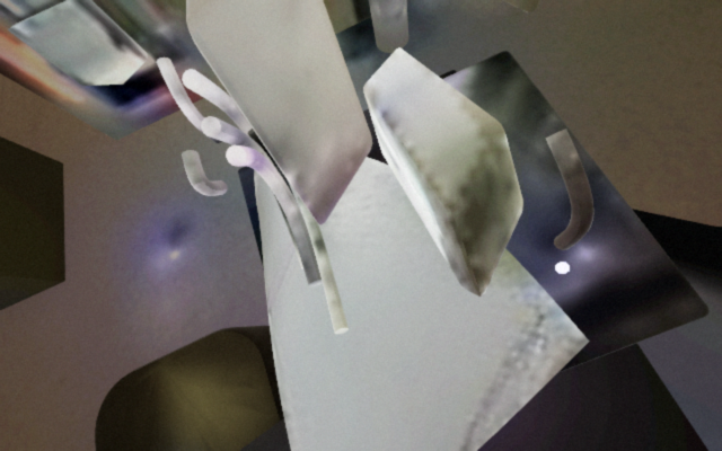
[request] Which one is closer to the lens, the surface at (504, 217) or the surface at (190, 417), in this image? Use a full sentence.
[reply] When the surface at (504, 217) and the surface at (190, 417) are compared by distance to the camera, the closer is the surface at (504, 217).
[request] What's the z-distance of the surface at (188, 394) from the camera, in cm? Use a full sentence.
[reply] As far as I can tell, the surface at (188, 394) is 63.3 cm from the camera.
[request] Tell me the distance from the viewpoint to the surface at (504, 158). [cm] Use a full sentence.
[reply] The distance from the camera to the surface at (504, 158) is 11.9 cm.
